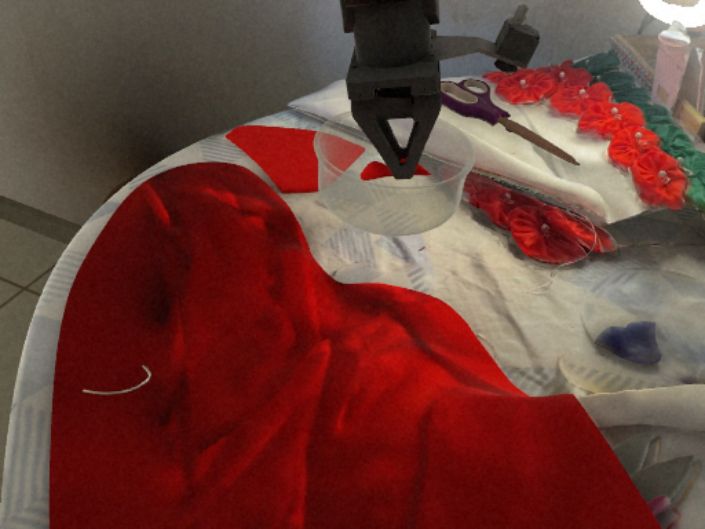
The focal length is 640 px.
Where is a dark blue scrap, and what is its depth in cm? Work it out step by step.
Location: (632, 343)
Edge pixels: (594, 342), (656, 342)
Apparent size = 656 - 594 = 62 px
Physical size: about 4.3 cm
Depth = focal length * physical size / apparent size = 640 * 4.3 / 62 = 44.4 cm
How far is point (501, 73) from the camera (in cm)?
77.0
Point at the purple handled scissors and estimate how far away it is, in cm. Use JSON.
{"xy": [488, 110], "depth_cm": 65.7}
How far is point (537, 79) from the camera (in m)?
0.72
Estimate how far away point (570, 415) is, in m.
0.30
